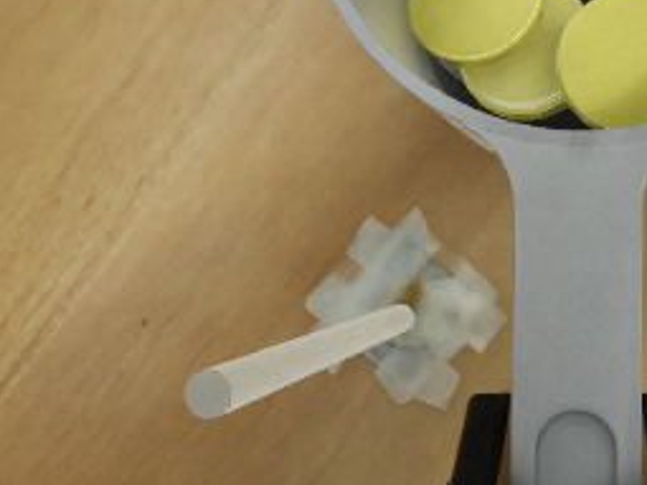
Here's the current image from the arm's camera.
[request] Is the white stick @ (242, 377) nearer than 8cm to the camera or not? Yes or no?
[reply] no
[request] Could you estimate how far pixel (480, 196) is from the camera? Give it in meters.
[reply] 0.218m
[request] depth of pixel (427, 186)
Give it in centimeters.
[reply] 22.3cm
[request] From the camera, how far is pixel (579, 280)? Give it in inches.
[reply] 4.4in
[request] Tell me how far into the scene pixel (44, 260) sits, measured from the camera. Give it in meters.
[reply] 0.256m
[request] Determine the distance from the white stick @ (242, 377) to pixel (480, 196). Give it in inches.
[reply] 4.1in
